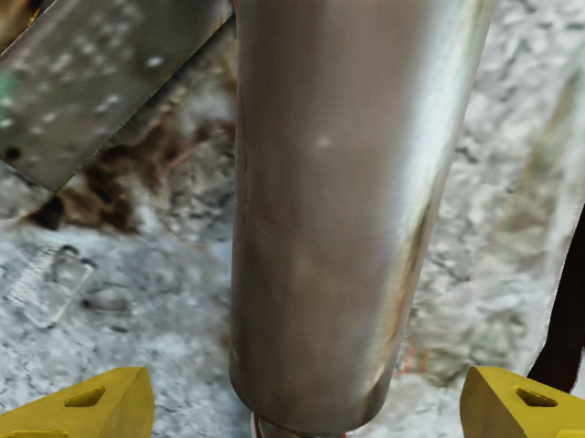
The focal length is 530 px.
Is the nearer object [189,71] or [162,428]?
[189,71]

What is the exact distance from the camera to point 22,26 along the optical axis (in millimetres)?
121

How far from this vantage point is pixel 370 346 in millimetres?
106

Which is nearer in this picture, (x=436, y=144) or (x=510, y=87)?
(x=436, y=144)

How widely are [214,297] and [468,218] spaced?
0.269ft

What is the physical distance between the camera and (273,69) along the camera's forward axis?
8.1 centimetres

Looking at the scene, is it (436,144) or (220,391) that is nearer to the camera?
(436,144)

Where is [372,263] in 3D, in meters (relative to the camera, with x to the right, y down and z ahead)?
(0.014, 0.008, 0.094)

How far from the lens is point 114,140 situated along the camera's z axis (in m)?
0.146

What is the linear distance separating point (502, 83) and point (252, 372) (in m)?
0.089

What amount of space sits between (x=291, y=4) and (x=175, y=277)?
0.369 feet

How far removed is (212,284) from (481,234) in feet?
0.270

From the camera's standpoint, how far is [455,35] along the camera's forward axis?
7.6cm

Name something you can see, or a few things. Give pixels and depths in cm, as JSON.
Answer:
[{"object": "brown soldering iron holder", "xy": [341, 209], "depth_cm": 8.7}]

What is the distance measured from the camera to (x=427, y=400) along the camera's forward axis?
18.5 cm

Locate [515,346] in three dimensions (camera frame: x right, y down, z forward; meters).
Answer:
(0.070, 0.040, 0.168)

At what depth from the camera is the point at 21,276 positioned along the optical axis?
176mm

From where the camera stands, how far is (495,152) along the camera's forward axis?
0.136 m
